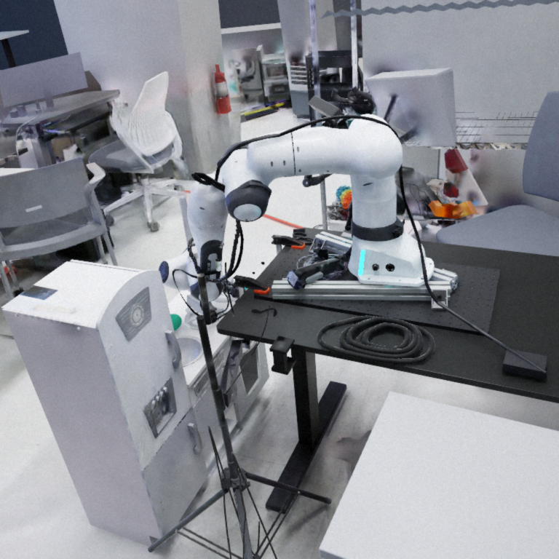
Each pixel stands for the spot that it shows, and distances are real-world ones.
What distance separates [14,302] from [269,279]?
2.186 ft

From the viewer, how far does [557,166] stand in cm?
221.2

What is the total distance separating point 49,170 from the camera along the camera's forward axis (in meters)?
2.47

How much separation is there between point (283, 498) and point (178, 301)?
76.5 cm

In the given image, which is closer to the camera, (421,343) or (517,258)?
(421,343)

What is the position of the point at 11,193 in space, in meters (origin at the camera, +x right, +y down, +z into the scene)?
(-1.150, -0.367, 2.468)

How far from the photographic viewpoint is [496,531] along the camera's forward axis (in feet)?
3.23

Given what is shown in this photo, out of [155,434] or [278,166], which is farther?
[155,434]

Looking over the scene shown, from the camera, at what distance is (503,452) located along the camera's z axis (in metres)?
1.13

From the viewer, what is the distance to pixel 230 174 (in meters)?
1.41

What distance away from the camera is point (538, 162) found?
2.27m

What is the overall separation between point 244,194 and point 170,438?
74.4 cm

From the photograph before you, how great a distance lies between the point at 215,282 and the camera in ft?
5.15

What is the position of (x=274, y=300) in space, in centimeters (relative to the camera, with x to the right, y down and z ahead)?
(-1.3, 5.8, 155.5)

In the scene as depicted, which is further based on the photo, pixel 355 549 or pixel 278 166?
pixel 278 166

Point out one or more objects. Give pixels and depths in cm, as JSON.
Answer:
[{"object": "white chair", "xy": [156, 149], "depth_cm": 357.4}, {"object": "toy fridge door", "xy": [163, 399], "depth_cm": 161.2}, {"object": "toy freezer door", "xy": [177, 454], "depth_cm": 168.2}]

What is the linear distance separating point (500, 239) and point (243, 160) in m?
1.20

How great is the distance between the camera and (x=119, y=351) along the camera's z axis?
1.37 metres
